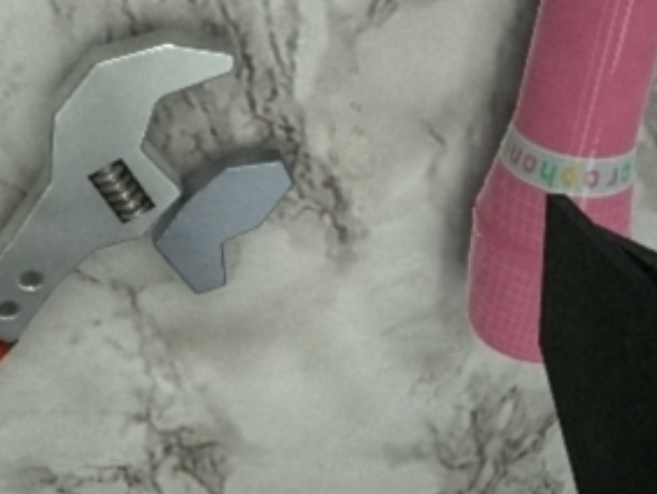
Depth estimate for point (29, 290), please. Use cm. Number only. 27.8
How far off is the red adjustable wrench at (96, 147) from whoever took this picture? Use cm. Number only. 25.2
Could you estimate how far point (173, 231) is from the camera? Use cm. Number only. 28.2
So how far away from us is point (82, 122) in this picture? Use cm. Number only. 24.5
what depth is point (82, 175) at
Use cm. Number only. 25.7
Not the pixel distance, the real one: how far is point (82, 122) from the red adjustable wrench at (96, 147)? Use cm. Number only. 1.0
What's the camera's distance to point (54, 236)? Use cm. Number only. 26.8
